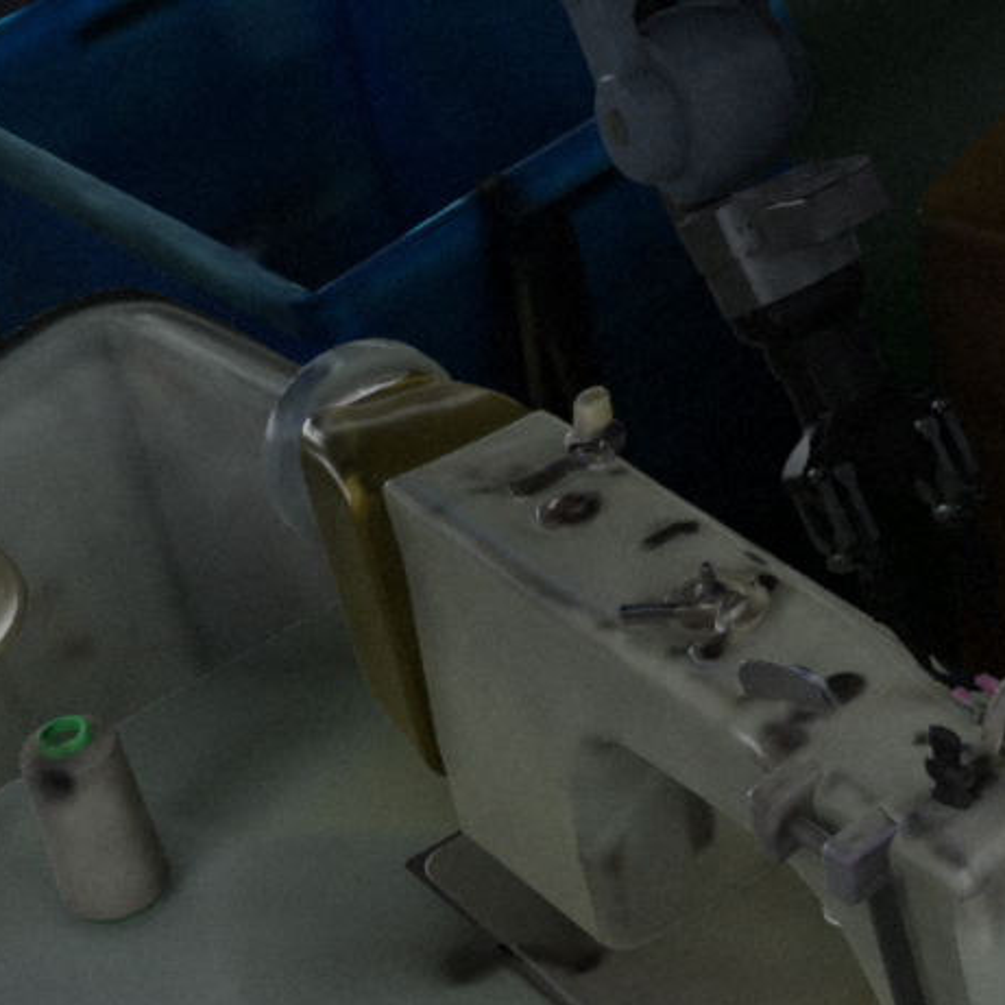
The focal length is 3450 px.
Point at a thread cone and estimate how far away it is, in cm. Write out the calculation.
Position in the image: (125, 868)
Edges: (61, 717), (129, 919)
Apparent size = sqrt((129 - 61)^2 + (919 - 717)^2) = 213 px
Physical size ≈ 11.5 cm
Distance = focal length * physical size / apparent size = 3450 * 11.5 / 213 = 186.3 cm
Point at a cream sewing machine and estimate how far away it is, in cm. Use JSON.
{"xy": [713, 816], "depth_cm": 171.1}
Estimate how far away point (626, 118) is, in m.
1.655
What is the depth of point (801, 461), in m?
1.691
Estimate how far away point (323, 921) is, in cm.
179.8
